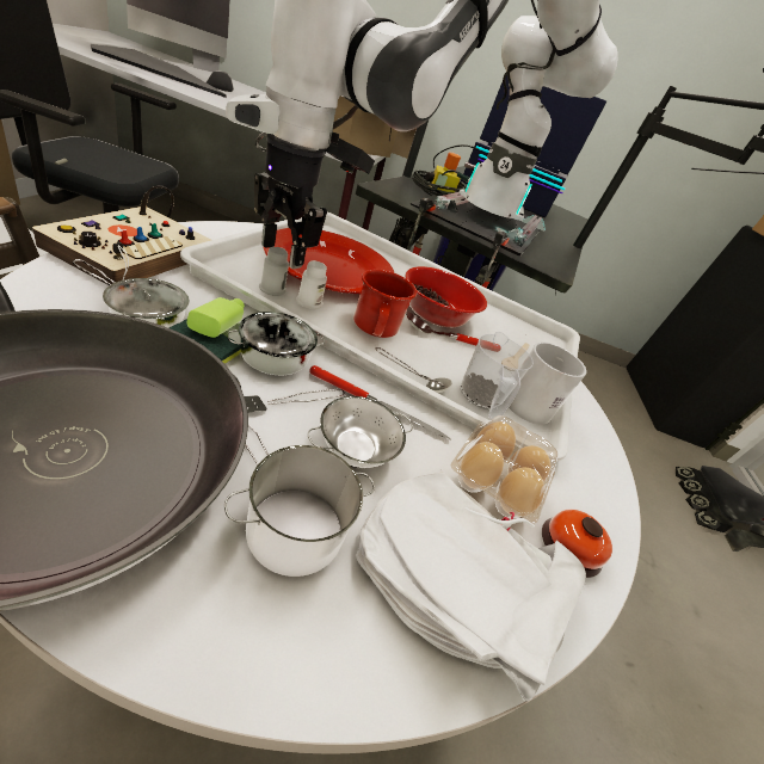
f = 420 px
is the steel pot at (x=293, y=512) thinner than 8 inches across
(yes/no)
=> yes
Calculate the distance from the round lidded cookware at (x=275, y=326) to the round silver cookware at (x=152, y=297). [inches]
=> 6.4
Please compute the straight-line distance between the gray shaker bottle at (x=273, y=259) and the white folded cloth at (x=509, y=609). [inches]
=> 22.0
